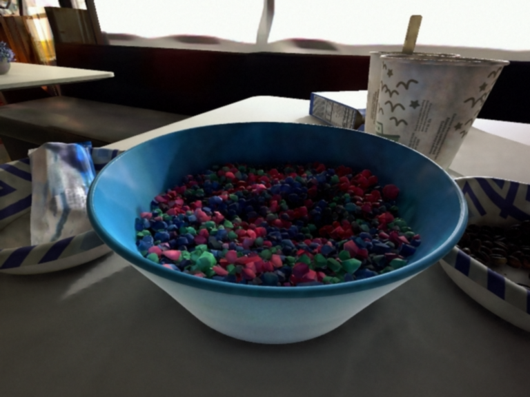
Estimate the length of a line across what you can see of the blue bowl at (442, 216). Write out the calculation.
Real span ≈ 12.6 cm
Edges: (96, 232), (463, 232)
Span in pixels = 463 - 96 = 367 px
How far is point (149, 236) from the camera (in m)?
0.129
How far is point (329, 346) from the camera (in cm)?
13.1
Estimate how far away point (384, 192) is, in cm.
17.1
